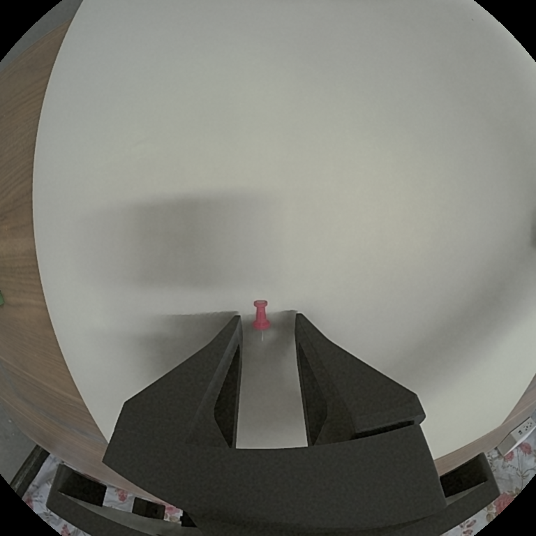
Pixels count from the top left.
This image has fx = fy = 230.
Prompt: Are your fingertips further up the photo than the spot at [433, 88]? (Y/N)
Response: N

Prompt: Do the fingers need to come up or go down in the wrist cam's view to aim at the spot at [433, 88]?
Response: up

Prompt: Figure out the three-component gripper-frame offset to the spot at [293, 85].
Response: right: 1.2 cm; up: 11.6 cm; forward: 3.0 cm

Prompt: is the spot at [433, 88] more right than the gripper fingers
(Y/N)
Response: Y

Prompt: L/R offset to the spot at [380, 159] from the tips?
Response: right: 5.6 cm

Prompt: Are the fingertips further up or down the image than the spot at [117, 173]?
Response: down

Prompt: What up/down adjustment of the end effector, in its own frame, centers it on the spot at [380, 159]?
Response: up: 8.1 cm

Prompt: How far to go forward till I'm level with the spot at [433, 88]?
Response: 3.3 cm

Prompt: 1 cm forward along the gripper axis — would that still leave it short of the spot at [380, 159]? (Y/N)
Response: Y

